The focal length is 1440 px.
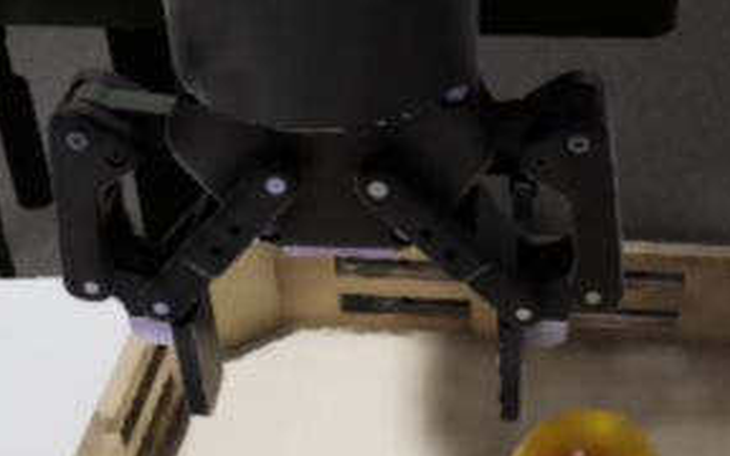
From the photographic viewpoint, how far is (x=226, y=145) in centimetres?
36.8

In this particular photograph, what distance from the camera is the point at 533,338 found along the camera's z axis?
39.8 centimetres

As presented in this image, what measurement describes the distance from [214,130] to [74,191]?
0.04 meters

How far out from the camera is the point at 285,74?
1.062 feet

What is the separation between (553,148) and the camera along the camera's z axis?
0.35 meters

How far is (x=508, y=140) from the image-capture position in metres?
0.37

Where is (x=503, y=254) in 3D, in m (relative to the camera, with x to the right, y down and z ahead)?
(0.037, 0.007, 0.382)

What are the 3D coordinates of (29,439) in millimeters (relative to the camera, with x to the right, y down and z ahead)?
(-138, 87, 599)

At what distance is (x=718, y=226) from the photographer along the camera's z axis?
192.5 cm

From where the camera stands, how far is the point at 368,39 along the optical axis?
1.049 feet

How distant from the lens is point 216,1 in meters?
0.32

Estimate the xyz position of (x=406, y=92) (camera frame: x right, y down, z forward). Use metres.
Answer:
(0.010, -0.031, 0.332)

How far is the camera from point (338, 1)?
0.31 meters
